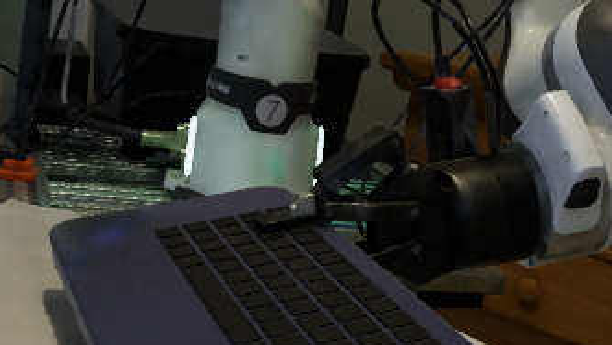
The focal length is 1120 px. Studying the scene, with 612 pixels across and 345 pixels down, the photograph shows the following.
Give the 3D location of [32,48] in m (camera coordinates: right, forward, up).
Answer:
(-0.332, 1.356, 0.150)

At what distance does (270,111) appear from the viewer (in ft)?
3.898

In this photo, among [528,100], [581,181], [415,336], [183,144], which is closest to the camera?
[415,336]

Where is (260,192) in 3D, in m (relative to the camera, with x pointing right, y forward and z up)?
(-0.032, 0.789, -0.014)

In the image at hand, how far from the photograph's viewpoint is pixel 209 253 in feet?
2.228

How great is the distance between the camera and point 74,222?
75.7 centimetres

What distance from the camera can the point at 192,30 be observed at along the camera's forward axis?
1505mm

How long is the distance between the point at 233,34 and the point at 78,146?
393mm

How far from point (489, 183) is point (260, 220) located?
15.0cm

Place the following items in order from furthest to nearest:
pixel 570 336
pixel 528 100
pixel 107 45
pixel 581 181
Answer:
1. pixel 570 336
2. pixel 107 45
3. pixel 528 100
4. pixel 581 181

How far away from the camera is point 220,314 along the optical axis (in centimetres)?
59.3

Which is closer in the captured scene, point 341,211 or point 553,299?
point 341,211

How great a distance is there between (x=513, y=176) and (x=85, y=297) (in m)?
0.286

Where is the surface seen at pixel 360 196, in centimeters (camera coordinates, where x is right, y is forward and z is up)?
(3.6, 73.3, -1.6)

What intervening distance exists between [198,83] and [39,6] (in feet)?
0.767

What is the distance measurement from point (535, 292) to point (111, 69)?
2.914 feet

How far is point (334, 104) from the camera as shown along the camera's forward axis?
60.39 inches

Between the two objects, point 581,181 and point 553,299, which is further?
point 553,299

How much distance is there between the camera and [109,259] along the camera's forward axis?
0.686 meters

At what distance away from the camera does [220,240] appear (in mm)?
699

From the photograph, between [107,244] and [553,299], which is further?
[553,299]

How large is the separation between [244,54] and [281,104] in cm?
6.6

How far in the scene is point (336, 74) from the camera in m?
1.517
